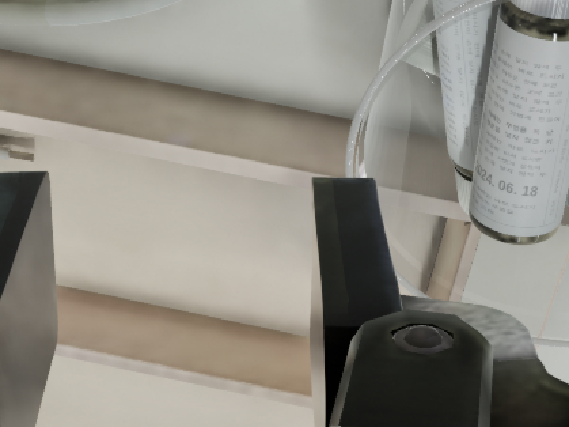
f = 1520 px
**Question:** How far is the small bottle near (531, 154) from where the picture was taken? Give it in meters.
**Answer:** Estimated at 0.367 meters.

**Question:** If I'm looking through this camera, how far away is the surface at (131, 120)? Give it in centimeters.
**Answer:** Its depth is about 44.1 centimeters.

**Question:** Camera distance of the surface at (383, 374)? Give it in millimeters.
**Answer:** 121 millimeters, roughly.

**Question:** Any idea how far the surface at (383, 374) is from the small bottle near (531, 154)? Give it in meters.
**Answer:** Best guess: 0.253 meters.

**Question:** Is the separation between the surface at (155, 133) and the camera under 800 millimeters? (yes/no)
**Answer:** yes

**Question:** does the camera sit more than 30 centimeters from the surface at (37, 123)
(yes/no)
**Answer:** yes

